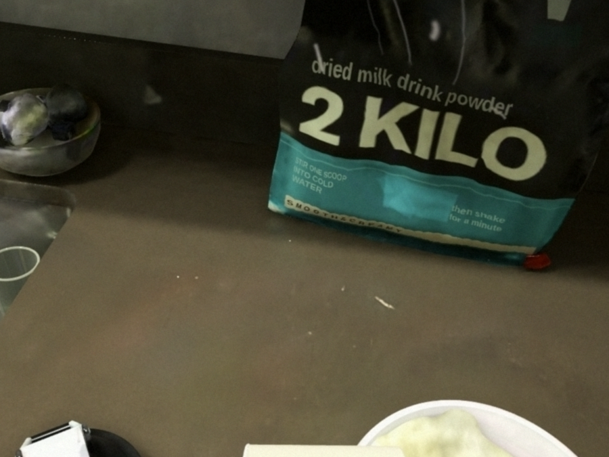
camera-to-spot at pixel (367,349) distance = 19.8 inches.
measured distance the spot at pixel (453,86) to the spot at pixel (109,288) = 13.3 inches.
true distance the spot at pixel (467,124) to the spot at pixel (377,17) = 4.6 inches.
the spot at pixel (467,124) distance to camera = 20.2 inches.
